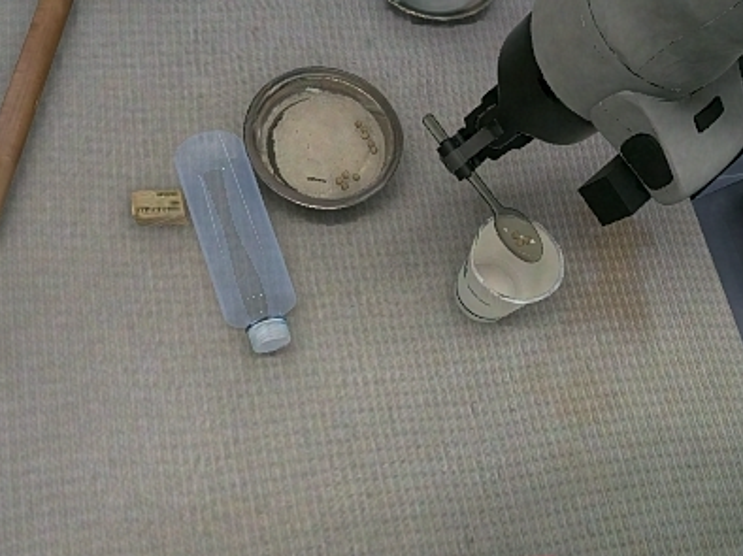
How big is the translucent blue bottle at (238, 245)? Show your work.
Physical size ≈ 15.8 cm
Opposite edges: (201, 133), (264, 320)
Size in the image = √((264 - 201)² + (320 - 133)²) = 197 px
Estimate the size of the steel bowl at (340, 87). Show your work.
Physical size ≈ 13.2 cm
Opposite edges: (252, 101), (393, 172)
Size in the image = √((393 - 252)² + (172 - 101)²) = 158 px
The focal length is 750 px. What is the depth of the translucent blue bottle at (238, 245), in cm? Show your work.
Distance from the camera = focal length · physical size / size in the image = 750 · 15.8 / 197 = 60.2 cm
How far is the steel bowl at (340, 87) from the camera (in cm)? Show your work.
Distance from the camera = focal length · physical size / size in the image = 750 · 13.2 / 158 = 62.7 cm
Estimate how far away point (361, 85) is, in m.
0.650
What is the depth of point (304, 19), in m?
0.707
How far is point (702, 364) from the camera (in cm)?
66.5
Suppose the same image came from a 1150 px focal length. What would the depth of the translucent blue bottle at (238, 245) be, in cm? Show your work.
Distance from the camera = focal length · physical size / size in the image = 1150 · 15.8 / 197 = 92.2 cm
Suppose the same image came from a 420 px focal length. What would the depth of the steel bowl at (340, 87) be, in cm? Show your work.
Distance from the camera = focal length · physical size / size in the image = 420 · 13.2 / 158 = 35.1 cm
